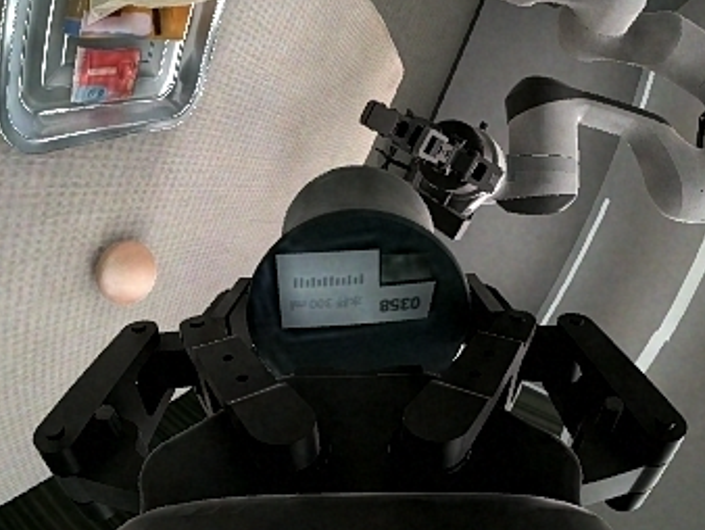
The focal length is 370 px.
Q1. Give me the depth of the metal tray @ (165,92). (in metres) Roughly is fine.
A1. Roughly 0.26 metres from the viewpoint.

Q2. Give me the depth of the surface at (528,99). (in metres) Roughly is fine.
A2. Roughly 0.39 metres from the viewpoint.

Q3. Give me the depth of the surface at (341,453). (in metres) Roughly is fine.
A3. Roughly 0.06 metres from the viewpoint.

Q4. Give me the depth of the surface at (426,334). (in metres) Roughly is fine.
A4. Roughly 0.13 metres from the viewpoint.

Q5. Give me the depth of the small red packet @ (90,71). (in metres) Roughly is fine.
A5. Roughly 0.18 metres from the viewpoint.

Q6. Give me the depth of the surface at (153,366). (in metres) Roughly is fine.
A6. Roughly 0.10 metres from the viewpoint.

